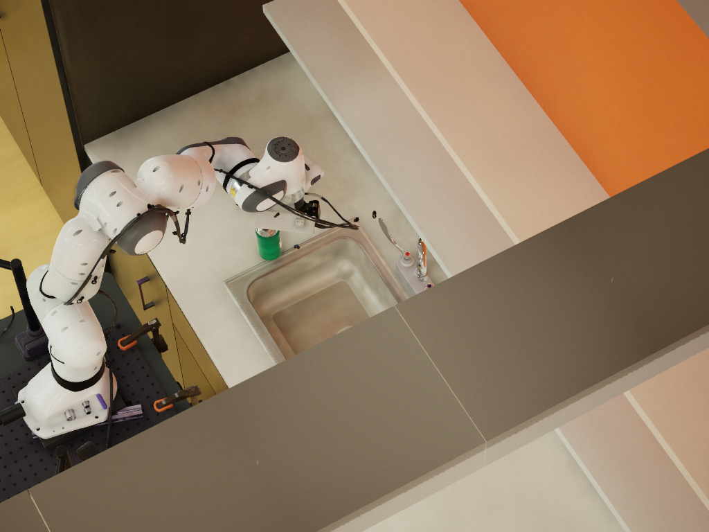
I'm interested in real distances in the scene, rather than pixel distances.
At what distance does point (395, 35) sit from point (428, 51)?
0.076 metres

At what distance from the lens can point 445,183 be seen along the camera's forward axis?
13.771 ft

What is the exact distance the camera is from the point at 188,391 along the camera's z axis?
4.479 meters

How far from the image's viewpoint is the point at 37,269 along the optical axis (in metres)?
4.204

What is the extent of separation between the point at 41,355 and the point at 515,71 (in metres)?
1.416

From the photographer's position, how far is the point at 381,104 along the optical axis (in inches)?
169.56

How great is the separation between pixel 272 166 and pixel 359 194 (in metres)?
0.580

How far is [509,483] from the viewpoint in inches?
172.57

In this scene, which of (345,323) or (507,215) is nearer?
(507,215)

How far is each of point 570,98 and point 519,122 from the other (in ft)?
0.515

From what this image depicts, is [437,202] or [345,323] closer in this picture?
[437,202]

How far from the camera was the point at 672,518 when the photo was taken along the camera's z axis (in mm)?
3790

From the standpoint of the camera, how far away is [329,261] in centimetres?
478.3

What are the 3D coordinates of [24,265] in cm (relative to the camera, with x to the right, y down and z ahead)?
(-95.4, -0.1, 570.9)

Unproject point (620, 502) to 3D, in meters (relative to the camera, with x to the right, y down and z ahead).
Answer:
(0.513, 0.456, 3.804)

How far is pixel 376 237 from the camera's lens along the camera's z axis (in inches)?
186.05

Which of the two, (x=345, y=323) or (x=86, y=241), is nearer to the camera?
(x=86, y=241)
